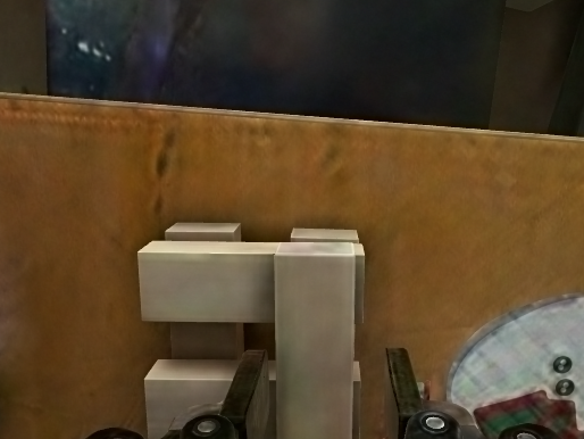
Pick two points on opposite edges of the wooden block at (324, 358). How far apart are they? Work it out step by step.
True span ≈ 2.4 cm
Edges: (276, 358), (353, 358)
Span in pixels = 353 - 276 = 77 px
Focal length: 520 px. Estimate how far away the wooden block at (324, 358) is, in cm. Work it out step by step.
Depth = focal length · true span / span in pixels = 520 · 2.4 / 77 = 16.2 cm
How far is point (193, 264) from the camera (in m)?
0.171
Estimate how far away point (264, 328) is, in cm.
20.8
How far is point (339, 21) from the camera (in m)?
0.692
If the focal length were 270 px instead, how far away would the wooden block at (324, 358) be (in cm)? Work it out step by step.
Depth = focal length · true span / span in pixels = 270 · 2.4 / 77 = 8.4 cm
